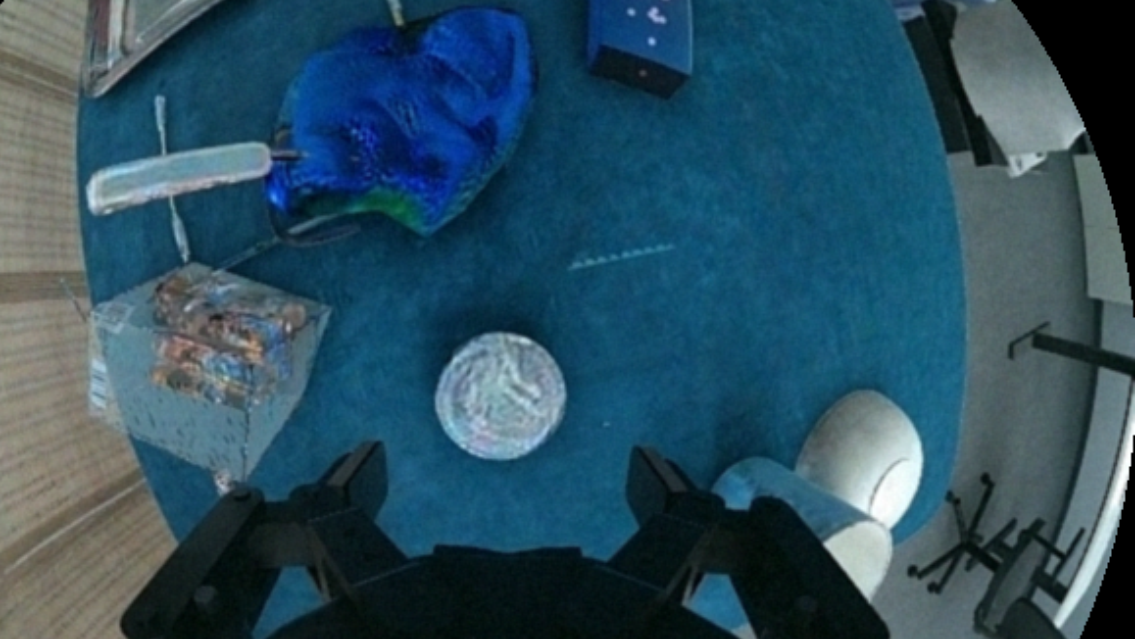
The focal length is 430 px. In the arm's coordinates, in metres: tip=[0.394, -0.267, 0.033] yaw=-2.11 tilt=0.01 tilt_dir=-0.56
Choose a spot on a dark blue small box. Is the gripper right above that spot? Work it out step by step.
Dark blue small box: at (622, 4)
Where the gripper would land: (507, 411)
Gap right in the picture ≈ 0.053 m
Gap up in the picture ≈ 0.213 m
Picture right, in the arm's axes = (cos(yaw), sin(yaw)) = (cos(-2.11), sin(-2.11)) = (-0.513, -0.858)
Picture up, in the arm's axes = (-sin(yaw), cos(yaw)) = (0.858, -0.513)
Move = gap right · picture right + gap up · picture up = 0.053 · (-0.513, -0.858) + 0.213 · (0.858, -0.513) = (0.156, -0.155) m
New position = tip + move = (0.394, -0.267) + (0.156, -0.155) = (0.550, -0.422) m
Length of the move = √(0.156² + (-0.155)²) = 0.220 m
Lined up (within 0.02 m)? 0.220 ≥ 0.02, so no
